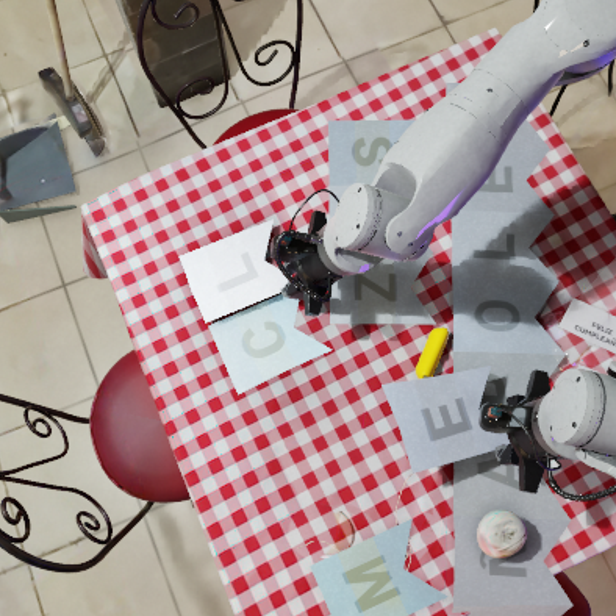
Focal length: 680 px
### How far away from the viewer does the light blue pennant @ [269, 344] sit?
101.9 cm.

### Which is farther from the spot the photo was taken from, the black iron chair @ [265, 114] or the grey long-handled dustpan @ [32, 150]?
The grey long-handled dustpan.

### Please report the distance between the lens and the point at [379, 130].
111.9 cm.

